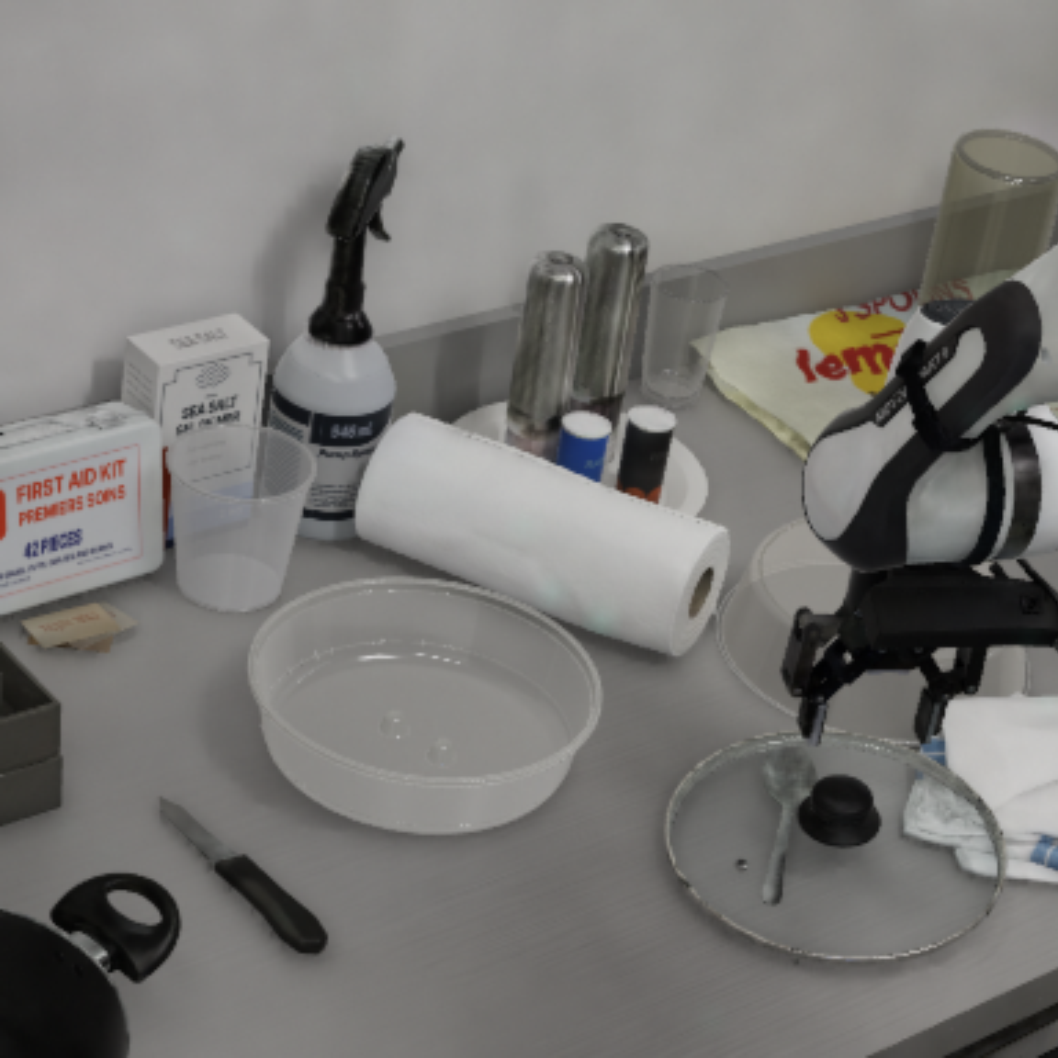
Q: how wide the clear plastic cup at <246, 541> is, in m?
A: 0.09
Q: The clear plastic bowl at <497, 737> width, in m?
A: 0.25
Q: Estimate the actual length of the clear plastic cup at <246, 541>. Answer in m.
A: 0.15
